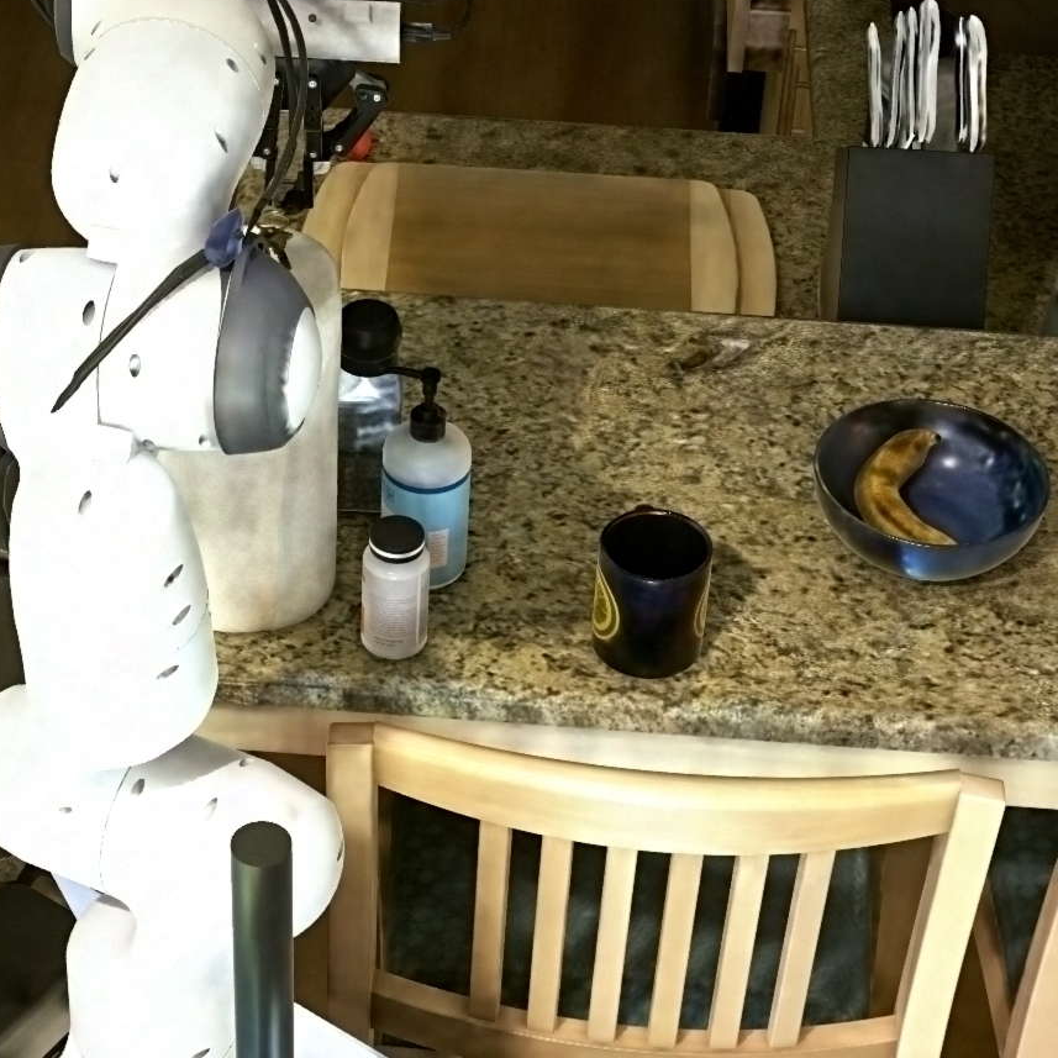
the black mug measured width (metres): 0.08
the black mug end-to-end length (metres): 0.13
